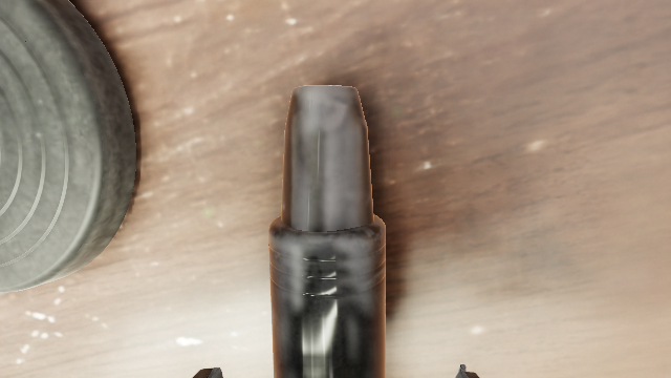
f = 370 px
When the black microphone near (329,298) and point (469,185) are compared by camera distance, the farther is point (469,185).
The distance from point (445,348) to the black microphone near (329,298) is 57 millimeters.
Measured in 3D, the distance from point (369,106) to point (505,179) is 45 millimeters.
